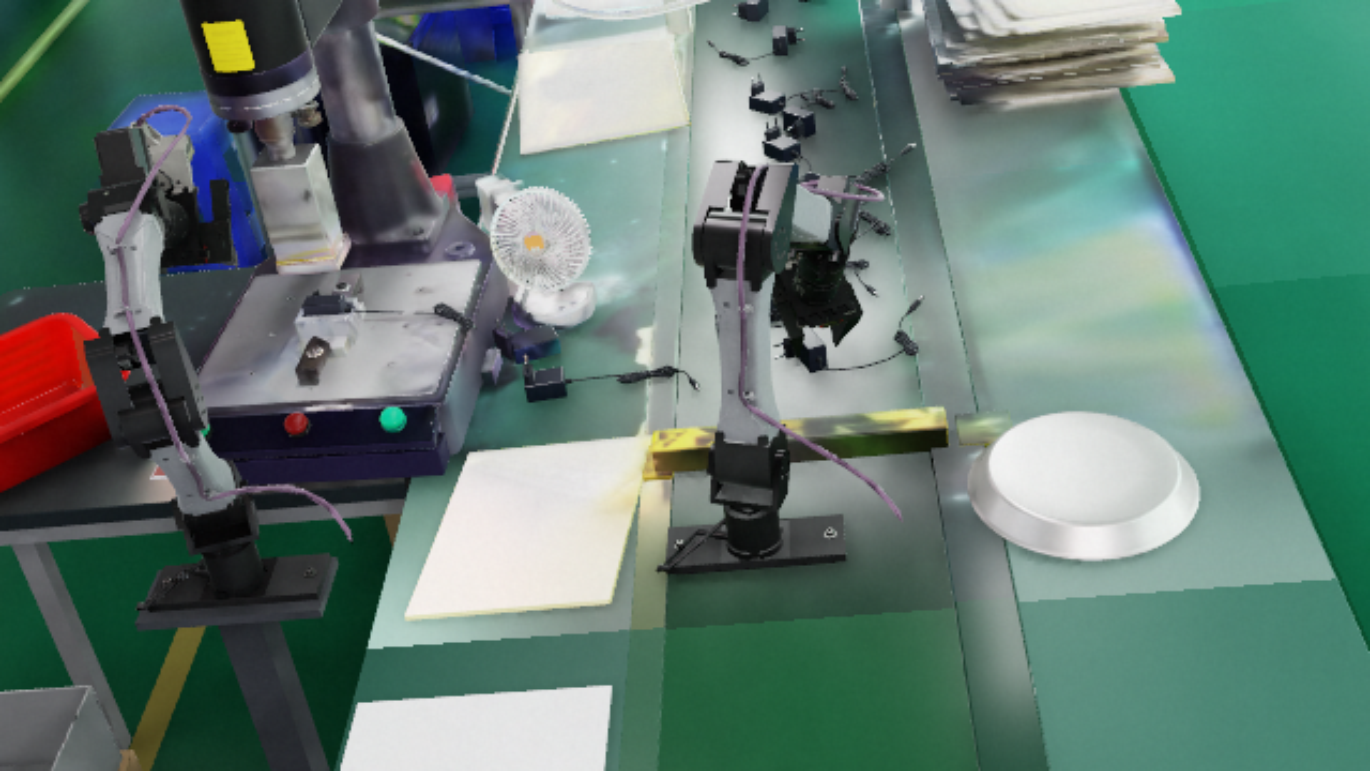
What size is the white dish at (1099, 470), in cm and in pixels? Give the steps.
True span ~ 26.3 cm
Opposite edges: (967, 486), (1198, 486)
Apparent span = 1198 - 967 = 231 px
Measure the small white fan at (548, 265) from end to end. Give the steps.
True span ~ 21.3 cm
Opposite edges: (524, 189), (569, 327)
Apparent span = sqrt((569 - 524)**2 + (327 - 189)**2) = 145 px
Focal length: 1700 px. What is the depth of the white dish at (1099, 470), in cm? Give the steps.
Depth = focal length * true span / apparent span = 1700 * 26.3 / 231 = 193.5 cm
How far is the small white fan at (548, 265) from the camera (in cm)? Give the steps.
Depth = focal length * true span / apparent span = 1700 * 21.3 / 145 = 249.7 cm
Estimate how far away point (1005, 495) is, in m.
1.955
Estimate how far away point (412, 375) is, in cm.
222.8
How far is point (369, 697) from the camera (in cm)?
186.7
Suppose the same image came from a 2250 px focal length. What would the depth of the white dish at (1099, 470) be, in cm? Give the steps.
Depth = focal length * true span / apparent span = 2250 * 26.3 / 231 = 256.2 cm
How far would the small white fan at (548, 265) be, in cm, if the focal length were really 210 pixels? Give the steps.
Depth = focal length * true span / apparent span = 210 * 21.3 / 145 = 30.8 cm
